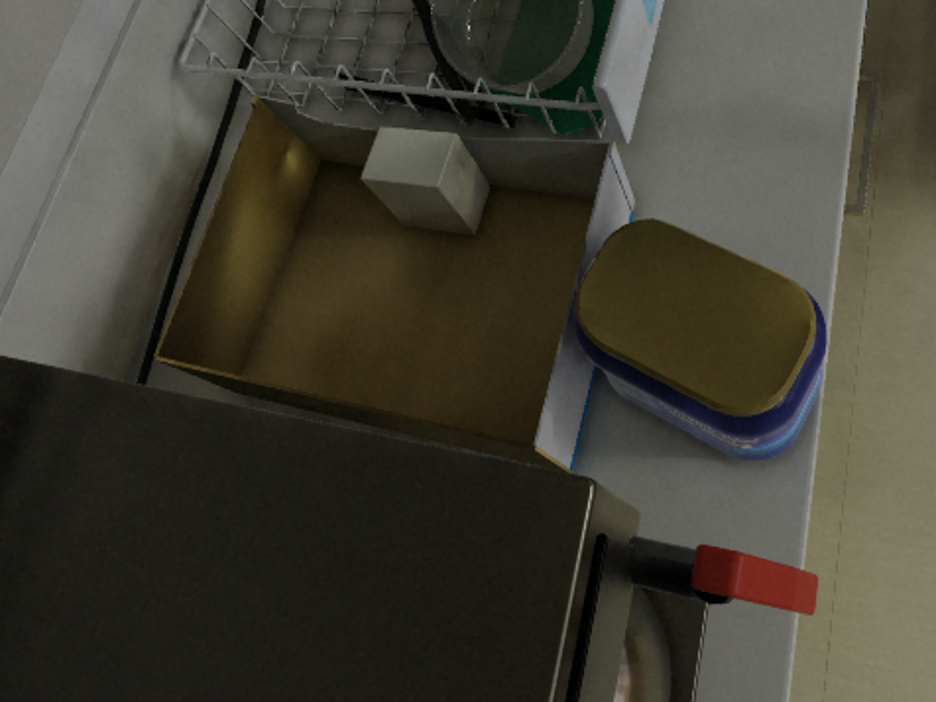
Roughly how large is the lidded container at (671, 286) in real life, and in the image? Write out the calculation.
Actual size: about 19.4 cm
Edge pixels: (582, 277), (817, 395)
Size in pixels = sqrt((817 - 582)^2 + (395 - 277)^2) = 263 px
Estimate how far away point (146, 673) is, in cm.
28.1
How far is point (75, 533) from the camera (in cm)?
30.5
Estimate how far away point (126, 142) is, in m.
0.81
